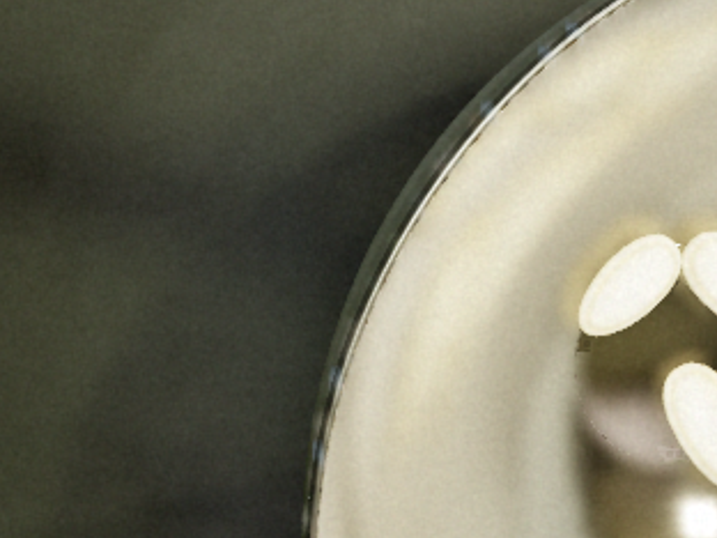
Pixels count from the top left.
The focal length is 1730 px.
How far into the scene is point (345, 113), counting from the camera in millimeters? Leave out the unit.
213
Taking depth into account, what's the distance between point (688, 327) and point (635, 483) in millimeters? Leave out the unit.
22
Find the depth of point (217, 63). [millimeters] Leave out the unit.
208
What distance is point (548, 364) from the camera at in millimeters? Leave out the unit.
223
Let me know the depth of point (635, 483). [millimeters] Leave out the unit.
230
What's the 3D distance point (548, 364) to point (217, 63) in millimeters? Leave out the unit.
57
